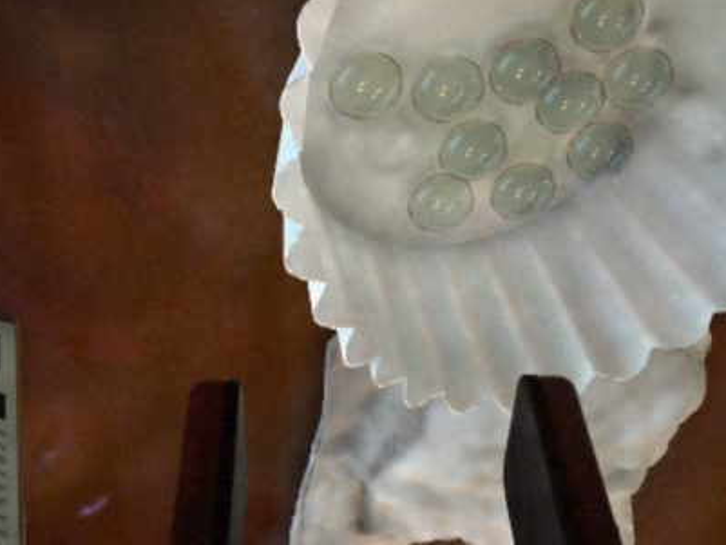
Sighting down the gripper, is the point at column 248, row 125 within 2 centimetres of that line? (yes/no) No.
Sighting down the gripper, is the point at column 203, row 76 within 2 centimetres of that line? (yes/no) No.
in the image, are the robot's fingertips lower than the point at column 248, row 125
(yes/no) Yes.
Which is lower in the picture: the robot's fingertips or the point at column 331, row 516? In the picture, the point at column 331, row 516 appears lower than the robot's fingertips.
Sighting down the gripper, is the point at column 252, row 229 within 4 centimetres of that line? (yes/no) No.
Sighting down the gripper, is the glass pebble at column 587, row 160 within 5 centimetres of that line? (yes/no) No.
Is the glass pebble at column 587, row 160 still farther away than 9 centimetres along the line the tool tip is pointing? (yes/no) Yes.
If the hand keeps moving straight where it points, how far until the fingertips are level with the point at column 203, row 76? Estimated 12.1 centimetres.
